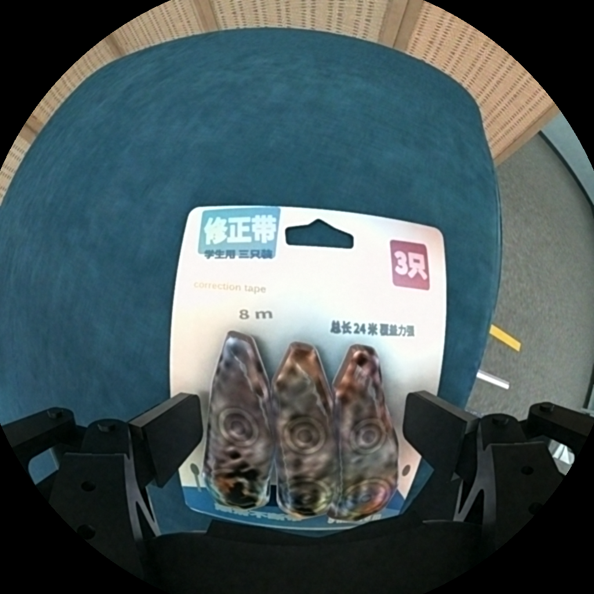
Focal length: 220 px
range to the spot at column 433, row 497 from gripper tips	20.0 centimeters.
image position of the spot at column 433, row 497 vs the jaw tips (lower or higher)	Lower.
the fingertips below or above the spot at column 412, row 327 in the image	Below.
